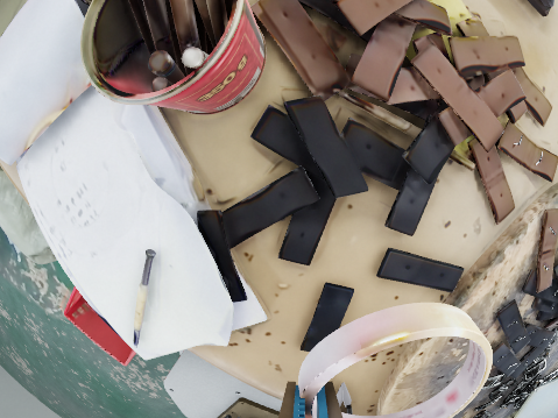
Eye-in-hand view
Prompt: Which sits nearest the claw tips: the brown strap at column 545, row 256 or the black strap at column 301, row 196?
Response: black strap

